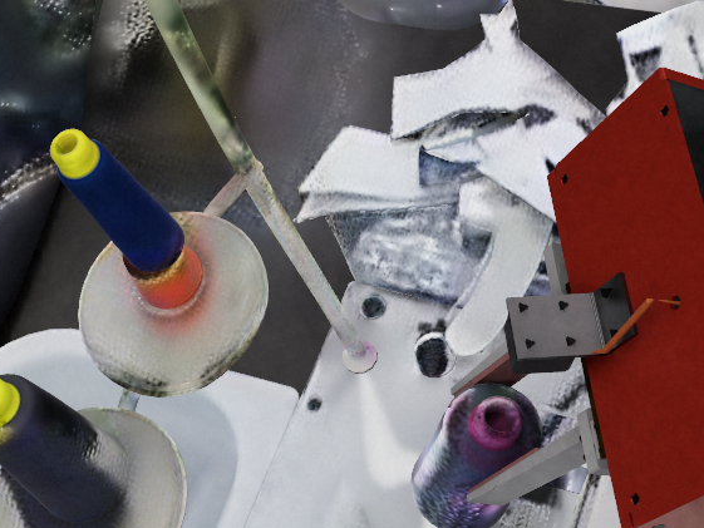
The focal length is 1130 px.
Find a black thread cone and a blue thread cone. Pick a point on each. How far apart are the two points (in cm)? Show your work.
Black thread cone: at (69, 443), depth ~ 53.2 cm
Blue thread cone: at (85, 159), depth ~ 50.2 cm
Offset across the image ~ 12.8 cm
Depth offset = 53.2 - 50.2 = 3.0 cm
Total distance = sqrt(offset across the image**2 + depth offset**2) = sqrt(12.8**2 + 3.0**2) = 13.1 cm
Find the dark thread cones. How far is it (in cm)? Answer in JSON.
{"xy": [480, 443], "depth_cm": 52.0}
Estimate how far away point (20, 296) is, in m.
1.855
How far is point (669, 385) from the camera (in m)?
0.406
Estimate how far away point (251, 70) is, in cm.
193.2
